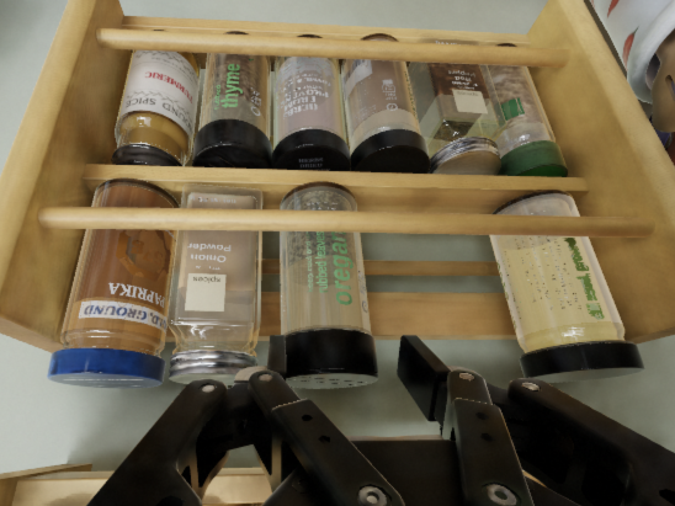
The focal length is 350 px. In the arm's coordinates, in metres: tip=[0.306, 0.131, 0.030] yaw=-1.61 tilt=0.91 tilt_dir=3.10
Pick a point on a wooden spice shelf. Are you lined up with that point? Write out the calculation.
Wooden spice shelf: pixel (621, 169)
Going straight down, the gripper lands at: (334, 263)
Gap right in the image ~ 0.154 m
Gap up in the image ~ 0.024 m
Image right, in the arm's axes = (cos(yaw), sin(yaw)) = (cos(-1.61), sin(-1.61)) = (-0.039, -0.999)
Image up, in the arm's axes = (-sin(yaw), cos(yaw)) = (0.999, -0.039)
Move = gap right * image right + gap up * image up = 0.154 * (-0.039, -0.999) + 0.024 * (0.999, -0.039) = (0.018, -0.155) m
Target = tip + move = (0.306, 0.131) + (0.018, -0.155) = (0.324, -0.024) m
Length of the move = sqrt(0.018**2 + (-0.155)**2) = 0.156 m
Lined up (within 0.02 m)? 0.156 >= 0.02, so no
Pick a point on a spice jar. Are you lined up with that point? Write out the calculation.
Spice jar: pixel (554, 301)
Going straight down, the gripper lands at: (334, 263)
Gap right in the image ~ 0.114 m
Gap up in the image ~ 0.002 m
Image right, in the arm's axes = (cos(yaw), sin(yaw)) = (cos(-1.61), sin(-1.61)) = (-0.039, -0.999)
Image up, in the arm's axes = (-sin(yaw), cos(yaw)) = (0.999, -0.039)
Move = gap right * image right + gap up * image up = 0.114 * (-0.039, -0.999) + 0.002 * (0.999, -0.039) = (-0.002, -0.114) m
Target = tip + move = (0.306, 0.131) + (-0.002, -0.114) = (0.304, 0.017) m
Length of the move = sqrt((-0.002)**2 + (-0.114)**2) = 0.114 m
Lined up (within 0.02 m)? 0.114 >= 0.02, so no
